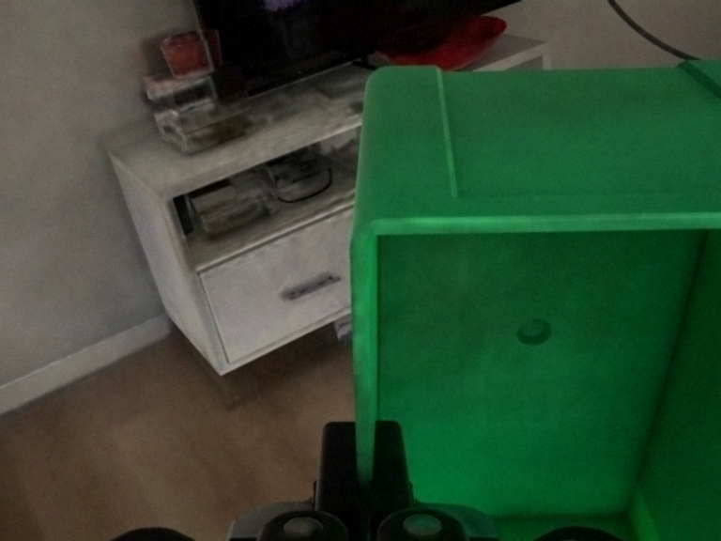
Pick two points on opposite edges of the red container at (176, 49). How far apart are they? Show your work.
Real span ≈ 12.4 cm
Opposite edges: (167, 60), (220, 47)
Span in the image = √((220 - 167)² + (60 - 47)²) = 55 px
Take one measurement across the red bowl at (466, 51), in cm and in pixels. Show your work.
Real span ≈ 31.2 cm
Opposite edges: (379, 54), (499, 37)
Span in the image = √((499 - 379)² + (54 - 37)²) = 121 px
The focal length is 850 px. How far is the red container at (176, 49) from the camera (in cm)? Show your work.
Distance = focal length × real span / span in the image = 850 × 12.4 / 55 = 191.6 cm
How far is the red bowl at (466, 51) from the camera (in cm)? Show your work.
Distance = focal length × real span / span in the image = 850 × 31.2 / 121 = 219.2 cm
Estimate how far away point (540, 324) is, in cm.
18.8
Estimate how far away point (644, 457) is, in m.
0.212
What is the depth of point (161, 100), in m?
1.979
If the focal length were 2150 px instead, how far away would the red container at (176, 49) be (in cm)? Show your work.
Distance = focal length × real span / span in the image = 2150 × 12.4 / 55 = 484.7 cm
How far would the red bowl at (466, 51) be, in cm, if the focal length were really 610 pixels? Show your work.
Distance = focal length × real span / span in the image = 610 × 31.2 / 121 = 157.3 cm
